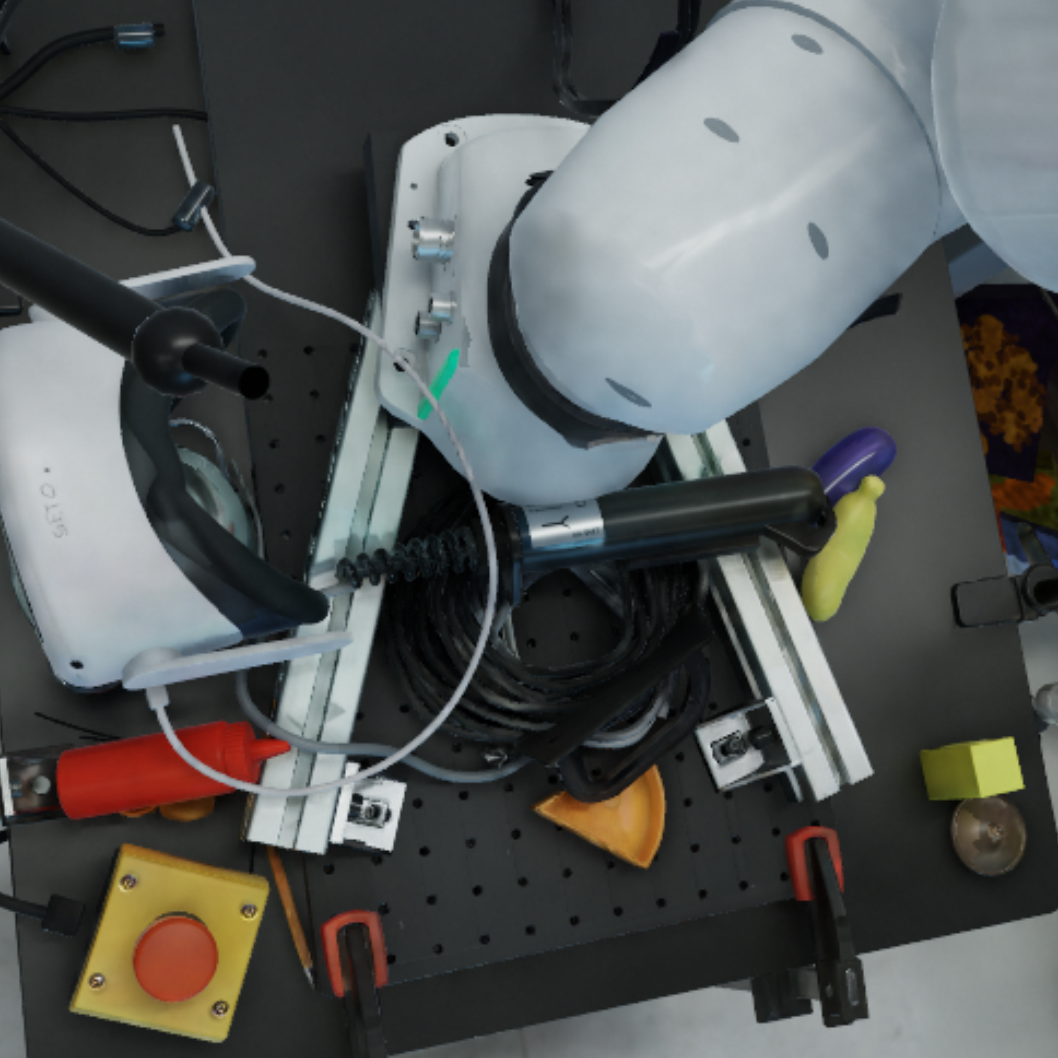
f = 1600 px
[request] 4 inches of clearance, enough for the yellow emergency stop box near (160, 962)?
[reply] Yep.
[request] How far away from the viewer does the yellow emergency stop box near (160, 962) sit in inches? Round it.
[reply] 28 inches.
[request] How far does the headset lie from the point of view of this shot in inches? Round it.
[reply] 28 inches.
